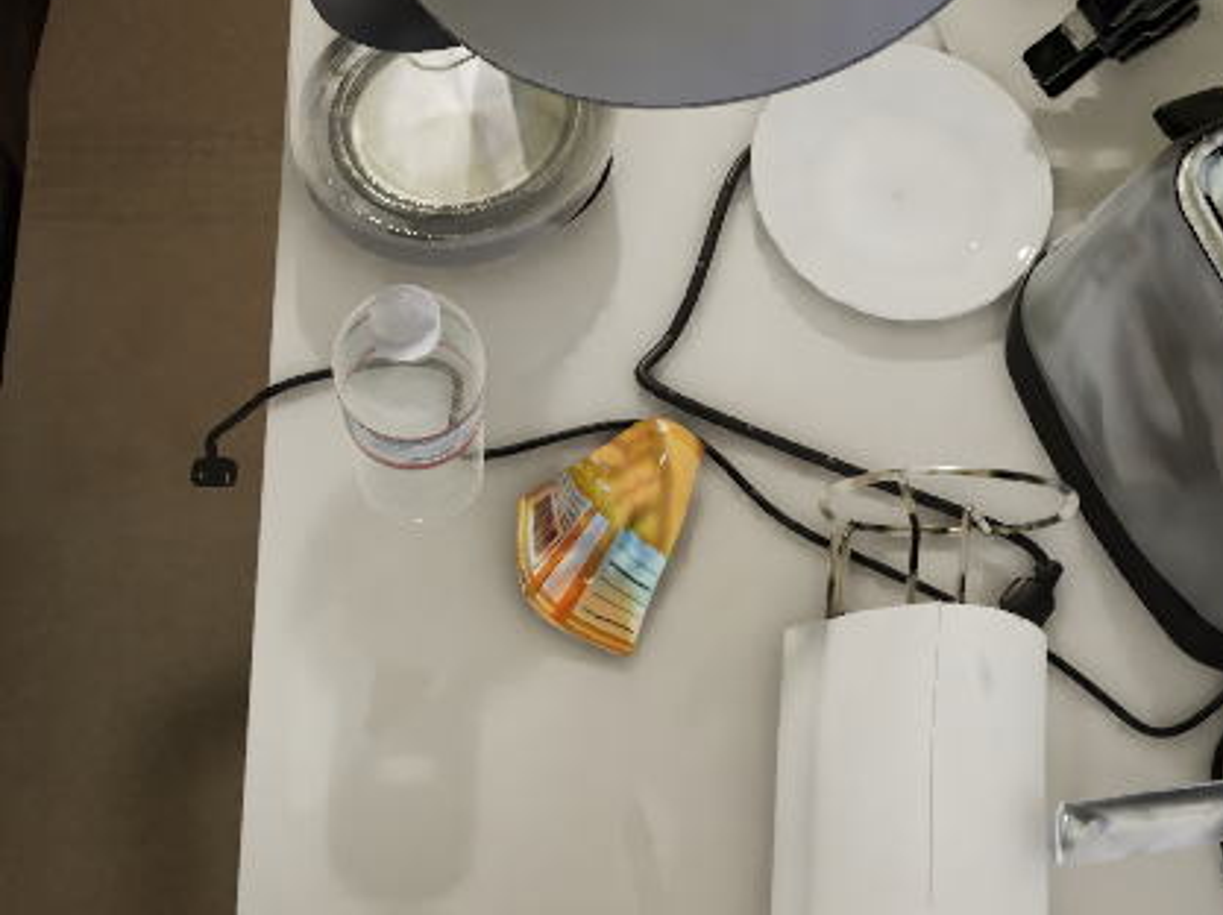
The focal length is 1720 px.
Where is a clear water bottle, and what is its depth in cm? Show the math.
Position in the image: (429, 461)
Edge pixels: (340, 409), (483, 409)
Apparent size = 483 - 340 = 143 px
Actual size ≈ 6.1 cm
Distance = focal length × actual size / apparent size = 1720 × 6.1 / 143 = 73.4 cm
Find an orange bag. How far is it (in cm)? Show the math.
Position in the image: (585, 570)
Edge pixels: (556, 624), (637, 422)
Apparent size = √((637 - 556)² + (624 - 422)²) = 218 px
Actual size ≈ 11.0 cm
Distance = focal length × actual size / apparent size = 1720 × 11.0 / 218 = 86.8 cm
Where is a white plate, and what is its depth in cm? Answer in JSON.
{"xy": [893, 162], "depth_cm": 96.7}
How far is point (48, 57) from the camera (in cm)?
173.8
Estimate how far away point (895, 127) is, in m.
0.976
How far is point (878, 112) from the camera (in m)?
0.976
